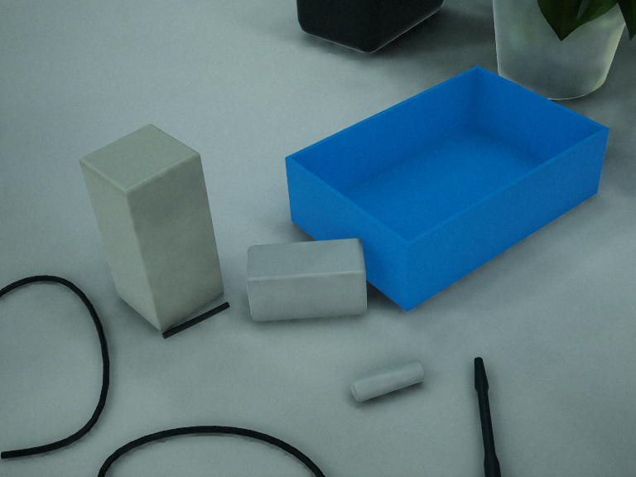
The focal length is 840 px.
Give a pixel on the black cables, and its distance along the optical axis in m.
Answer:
[157, 436], 0.558 m

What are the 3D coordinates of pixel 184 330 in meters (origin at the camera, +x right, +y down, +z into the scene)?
(-0.102, 0.070, 0.638)

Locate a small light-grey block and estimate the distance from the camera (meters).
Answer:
(337, 267), 0.614 meters

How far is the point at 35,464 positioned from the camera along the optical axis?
55.2cm

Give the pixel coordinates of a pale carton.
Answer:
(153, 250)

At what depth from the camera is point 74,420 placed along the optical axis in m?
0.578

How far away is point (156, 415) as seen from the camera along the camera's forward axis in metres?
0.577

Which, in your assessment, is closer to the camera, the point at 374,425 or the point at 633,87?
the point at 374,425

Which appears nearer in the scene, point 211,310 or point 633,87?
point 211,310

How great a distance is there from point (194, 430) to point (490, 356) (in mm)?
215

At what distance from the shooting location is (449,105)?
78.5 centimetres

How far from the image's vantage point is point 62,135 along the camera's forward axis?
0.865 meters

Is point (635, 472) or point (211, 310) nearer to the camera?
point (635, 472)

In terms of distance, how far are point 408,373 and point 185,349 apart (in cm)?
16.9

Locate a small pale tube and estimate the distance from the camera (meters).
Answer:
[366,392], 0.566 meters

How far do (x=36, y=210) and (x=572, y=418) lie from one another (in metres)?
0.497

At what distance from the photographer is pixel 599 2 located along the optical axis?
756 millimetres

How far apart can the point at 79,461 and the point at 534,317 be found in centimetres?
33.9

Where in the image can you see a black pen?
(491, 459)

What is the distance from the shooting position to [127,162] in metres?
0.576

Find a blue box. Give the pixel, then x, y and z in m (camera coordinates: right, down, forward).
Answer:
[437, 175], at (0.109, -0.057, 0.764)

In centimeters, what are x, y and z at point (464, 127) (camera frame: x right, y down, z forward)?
(14.2, -10.8, 81.6)

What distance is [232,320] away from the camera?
2.110ft
